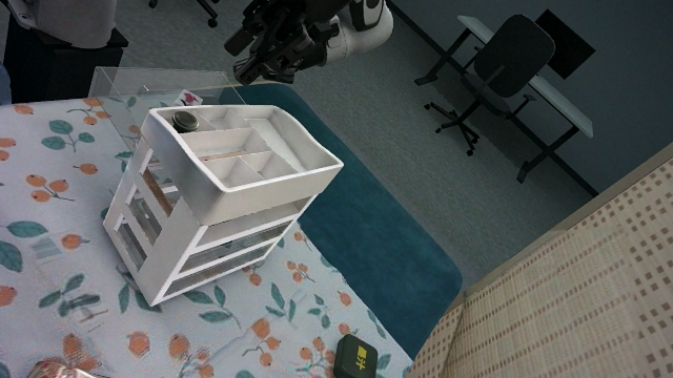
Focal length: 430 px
Distance from camera to the white organizer @ 164,184: does it exceed 10 in? Return JSON.
Answer:
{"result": true}
distance from camera to point 299,244 in inches? Return JSON.
Answer:
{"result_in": 32.0}
Which one is more distant from the lens: point 74,266 or point 615,339? Return JSON.
Answer:
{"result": "point 615,339"}
So how far away from us is point 79,335 in this picture in inches? Return JSON.
Answer:
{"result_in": 19.8}
I need to know: is point 531,335 nearer the camera than point 600,336 is? Return JSON.
Answer:
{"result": false}
More than 20 in between the camera and point 361,293? Return JSON.
Answer:
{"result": true}
